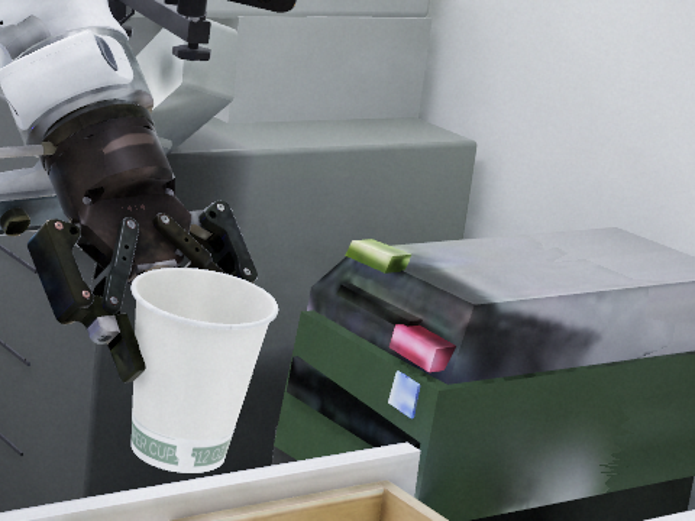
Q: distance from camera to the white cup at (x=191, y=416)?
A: In this image, the depth of the white cup at (x=191, y=416) is roughly 3.5 feet.
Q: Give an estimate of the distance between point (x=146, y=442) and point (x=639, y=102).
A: The real-world distance between point (x=146, y=442) and point (x=639, y=102) is approximately 4.9 feet.
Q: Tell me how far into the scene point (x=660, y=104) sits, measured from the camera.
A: Looking through the camera, point (x=660, y=104) is about 7.9 feet away.
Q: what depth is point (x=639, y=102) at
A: The range from the camera to point (x=639, y=102) is 8.0 feet.
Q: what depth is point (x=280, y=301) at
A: In this image, the depth of point (x=280, y=301) is roughly 8.3 feet.
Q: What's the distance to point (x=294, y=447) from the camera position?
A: In camera coordinates, point (x=294, y=447) has a depth of 7.5 feet.
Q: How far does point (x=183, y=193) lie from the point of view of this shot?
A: The z-distance from the camera to point (x=183, y=193) is 7.8 feet.
